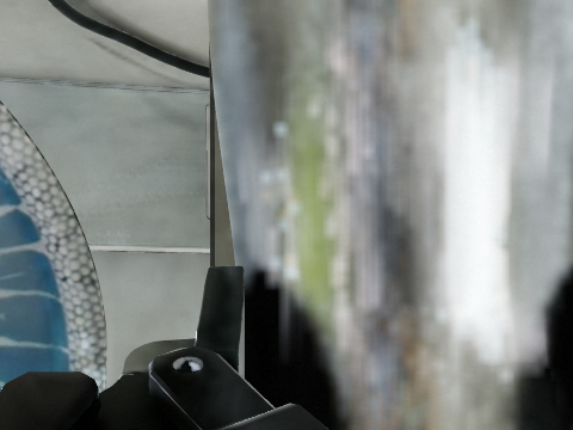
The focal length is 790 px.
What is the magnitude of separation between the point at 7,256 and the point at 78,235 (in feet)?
0.13

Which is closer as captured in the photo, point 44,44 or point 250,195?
point 250,195

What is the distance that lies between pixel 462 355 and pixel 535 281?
0.068 feet

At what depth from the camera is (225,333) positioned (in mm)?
129

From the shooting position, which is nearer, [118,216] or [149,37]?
[149,37]

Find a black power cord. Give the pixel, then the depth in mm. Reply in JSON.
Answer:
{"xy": [67, 11], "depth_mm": 383}

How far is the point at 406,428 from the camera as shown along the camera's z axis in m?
0.13

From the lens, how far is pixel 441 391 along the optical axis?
0.13 metres

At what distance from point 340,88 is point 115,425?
7.0cm

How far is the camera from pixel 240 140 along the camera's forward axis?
0.16 m

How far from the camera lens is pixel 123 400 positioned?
116 mm

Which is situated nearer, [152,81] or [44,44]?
[44,44]

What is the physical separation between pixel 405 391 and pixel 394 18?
65 millimetres

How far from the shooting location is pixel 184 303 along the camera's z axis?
0.52 metres

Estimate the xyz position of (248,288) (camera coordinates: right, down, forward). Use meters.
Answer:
(-0.008, 0.015, 0.158)

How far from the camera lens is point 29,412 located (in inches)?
4.05

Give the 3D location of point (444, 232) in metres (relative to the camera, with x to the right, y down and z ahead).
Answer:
(0.027, 0.003, 0.139)

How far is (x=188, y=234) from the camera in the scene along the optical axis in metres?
0.51
